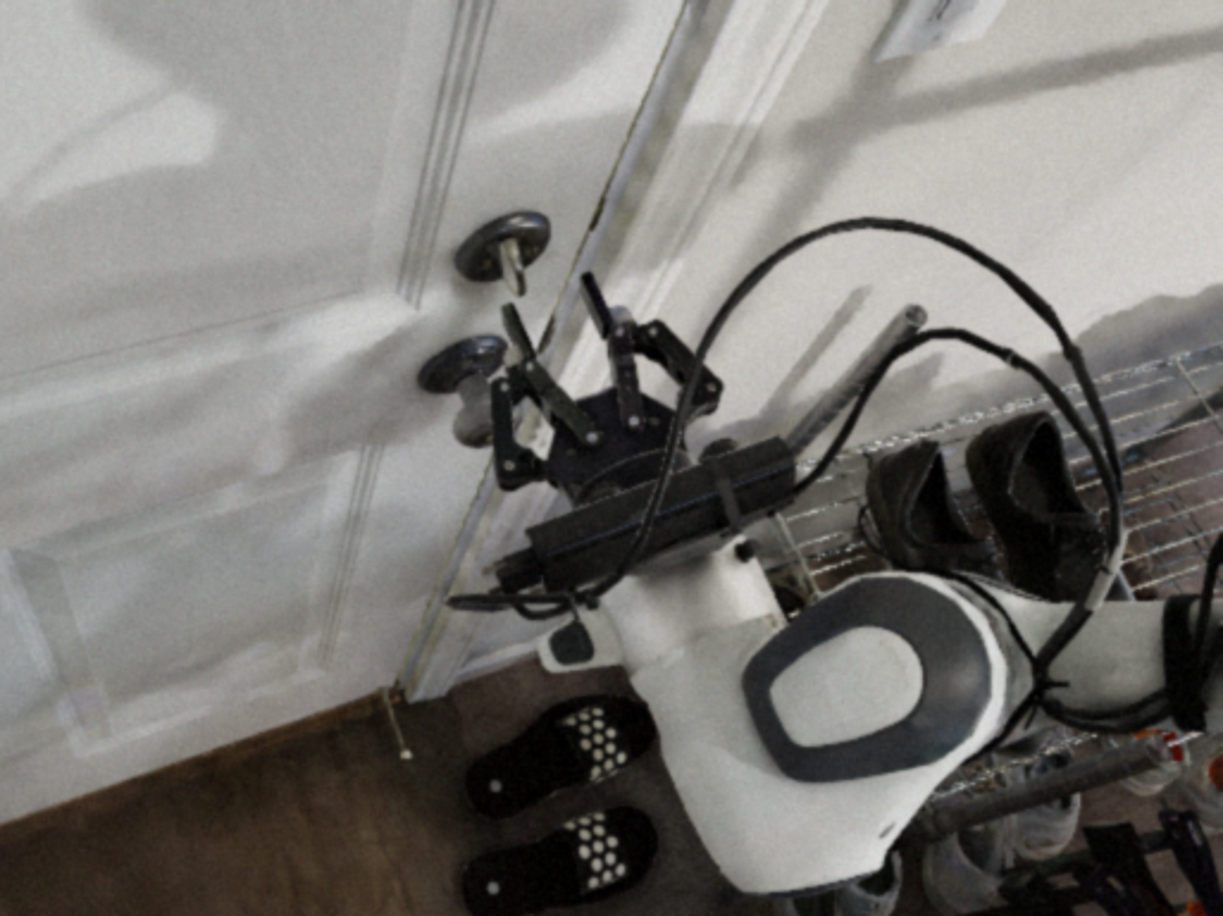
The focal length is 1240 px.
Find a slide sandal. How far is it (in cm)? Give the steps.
Position in the image: (570, 871)
Edge pixels: (465, 905), (657, 835)
Size in the image = √((657 - 465)² + (905 - 835)²) = 204 px
Real size ≈ 28.0 cm
Depth = focal length · real size / size in the image = 1240 · 28.0 / 204 = 170.2 cm
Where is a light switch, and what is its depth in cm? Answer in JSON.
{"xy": [926, 27], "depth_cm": 69.2}
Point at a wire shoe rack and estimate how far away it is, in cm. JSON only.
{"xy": [914, 831], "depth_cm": 119.1}
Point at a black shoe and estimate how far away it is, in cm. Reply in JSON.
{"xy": [930, 521], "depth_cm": 125.5}
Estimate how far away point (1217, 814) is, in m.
1.784
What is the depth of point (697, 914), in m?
1.659
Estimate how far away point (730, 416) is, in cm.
119.3
